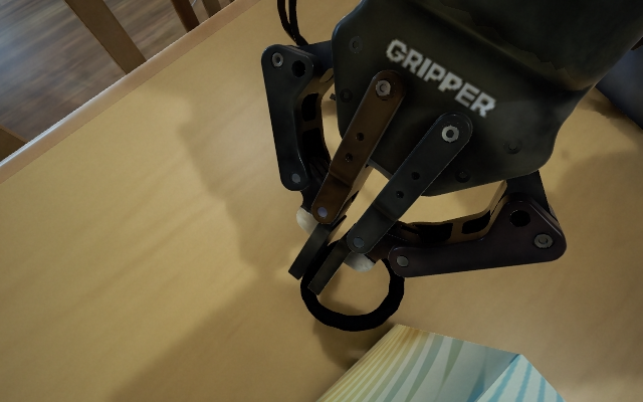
Operator: Farther one, the spot at pixel (523, 51) or the spot at pixel (393, 351)? Use a full sentence.
Robot: Of the spot at pixel (523, 51) and the spot at pixel (393, 351), the more distant from the viewpoint is the spot at pixel (393, 351).
Operator: I want to know how far the spot at pixel (393, 351) is from the spot at pixel (468, 253). Report lengths in m. Use a full sentence.
Robot: Taking depth into account, the spot at pixel (393, 351) and the spot at pixel (468, 253) are 0.079 meters apart.
Operator: What's the distance between the spot at pixel (349, 89) and the spot at pixel (36, 286)? Report lengths in m. Use a full sentence.
Robot: The Euclidean distance from the spot at pixel (349, 89) to the spot at pixel (36, 286) measures 0.240 meters.
Operator: Would you say the spot at pixel (468, 253) is behind the spot at pixel (36, 286), depth-wise, from the camera's view? Return a boolean.
Robot: False
Operator: How much distance separates the camera from the spot at pixel (349, 89)? Report lengths in m. Use a full sentence.
Robot: The distance between the lens and the spot at pixel (349, 89) is 0.115 meters.
Operator: Could you work out the distance between the spot at pixel (523, 51) and the spot at pixel (314, 397)? Report lengths in m. Use a full sentence.
Robot: A string stretched from the spot at pixel (523, 51) to the spot at pixel (314, 397) would measure 0.202 meters.
